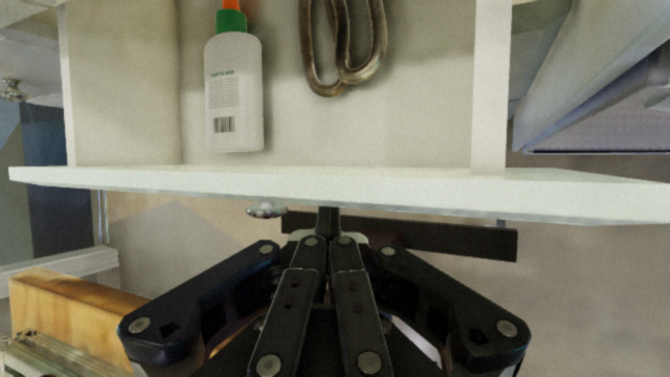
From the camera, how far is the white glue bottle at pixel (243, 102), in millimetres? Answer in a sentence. Along the camera's viewing axis, the white glue bottle at pixel (243, 102) is 265 mm out.
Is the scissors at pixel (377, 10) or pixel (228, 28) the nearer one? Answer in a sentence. Between pixel (228, 28) and the scissors at pixel (377, 10), the nearer to the camera turns out to be the scissors at pixel (377, 10).
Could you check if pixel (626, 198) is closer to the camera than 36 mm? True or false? false
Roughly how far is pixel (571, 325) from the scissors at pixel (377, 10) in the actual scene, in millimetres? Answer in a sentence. A straight line from pixel (571, 325) to the scissors at pixel (377, 10) would be 959 mm long.
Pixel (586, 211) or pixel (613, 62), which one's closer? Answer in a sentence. Between pixel (613, 62) and pixel (586, 211), the one more in the foreground is pixel (586, 211).
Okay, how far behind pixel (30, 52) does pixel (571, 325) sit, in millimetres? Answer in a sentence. The depth of pixel (571, 325) exceeds that of pixel (30, 52) by 531 mm.
